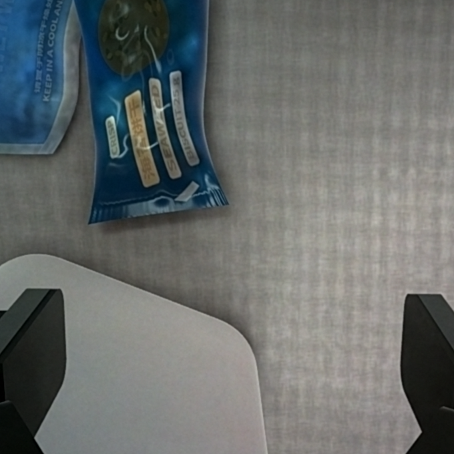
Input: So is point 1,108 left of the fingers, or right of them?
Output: Left
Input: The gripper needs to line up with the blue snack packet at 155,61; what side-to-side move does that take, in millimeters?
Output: Left 33 millimeters
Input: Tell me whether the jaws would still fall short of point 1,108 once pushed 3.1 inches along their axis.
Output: Yes
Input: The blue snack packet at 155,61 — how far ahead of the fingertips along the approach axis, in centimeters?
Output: About 13 centimeters
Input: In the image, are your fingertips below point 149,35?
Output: Yes
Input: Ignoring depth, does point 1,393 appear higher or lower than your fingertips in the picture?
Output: Lower
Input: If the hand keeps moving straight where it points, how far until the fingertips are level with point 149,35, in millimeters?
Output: About 132 millimeters
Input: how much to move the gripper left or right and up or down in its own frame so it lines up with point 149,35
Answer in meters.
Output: Left 0.03 meters / up 0.06 meters
